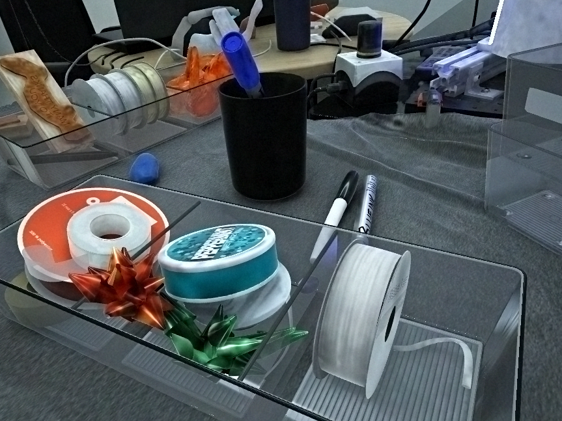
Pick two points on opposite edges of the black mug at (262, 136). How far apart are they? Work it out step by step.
Real size: about 12.9 cm
Opposite edges: (262, 73), (262, 200)
Size in the image = 200 - 73 = 127 px
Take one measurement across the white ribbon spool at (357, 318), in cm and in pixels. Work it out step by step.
Real size: about 6.9 cm
Opposite edges: (341, 378), (378, 248)
Size in the image = sqrt((378 - 341)^2 + (378 - 248)^2) = 135 px
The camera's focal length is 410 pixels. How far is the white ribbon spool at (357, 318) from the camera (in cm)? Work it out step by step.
Distance = focal length * real size / size in the image = 410 * 6.9 / 135 = 21.0 cm
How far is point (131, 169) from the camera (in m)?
0.471
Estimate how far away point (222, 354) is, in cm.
22.2
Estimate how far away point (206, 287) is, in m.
0.242
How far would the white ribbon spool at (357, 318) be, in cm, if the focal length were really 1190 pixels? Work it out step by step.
Distance = focal length * real size / size in the image = 1190 * 6.9 / 135 = 60.8 cm
